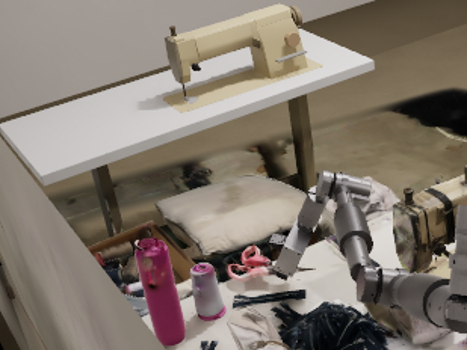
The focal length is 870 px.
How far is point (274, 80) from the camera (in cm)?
299.0
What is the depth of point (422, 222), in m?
1.72
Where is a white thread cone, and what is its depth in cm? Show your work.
Location: (204, 297)
Edges: (197, 264), (214, 319)
Apparent size = √((214 − 197)² + (319 − 264)²) = 58 px
True size ≈ 12.8 cm
Depth = focal length × true size ÷ apparent size = 870 × 12.8 ÷ 58 = 192.0 cm
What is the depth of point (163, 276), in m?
1.71
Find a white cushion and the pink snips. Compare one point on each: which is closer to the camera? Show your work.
White cushion: at (197, 217), depth ≈ 254.1 cm
Pink snips: at (251, 273), depth ≈ 194.0 cm
Comparison: 194.0 < 254.1
Closer: pink snips
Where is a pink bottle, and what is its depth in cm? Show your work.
Location: (159, 263)
Edges: (145, 295), (176, 287)
Apparent size = √((176 − 145)² + (295 − 287)²) = 32 px
True size ≈ 6.4 cm
Depth = focal length × true size ÷ apparent size = 870 × 6.4 ÷ 32 = 174.0 cm
